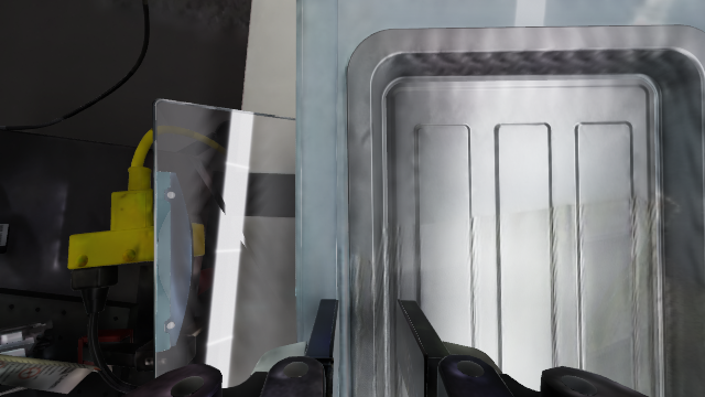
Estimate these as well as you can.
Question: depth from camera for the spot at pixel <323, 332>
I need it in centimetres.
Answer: 7.4 cm

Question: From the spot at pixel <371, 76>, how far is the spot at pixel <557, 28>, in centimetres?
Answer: 7.6 cm

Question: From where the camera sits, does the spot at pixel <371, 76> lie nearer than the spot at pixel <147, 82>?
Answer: Yes

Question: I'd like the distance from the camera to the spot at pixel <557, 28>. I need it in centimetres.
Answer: 10.6 cm

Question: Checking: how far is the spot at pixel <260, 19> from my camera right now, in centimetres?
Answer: 31.1 cm

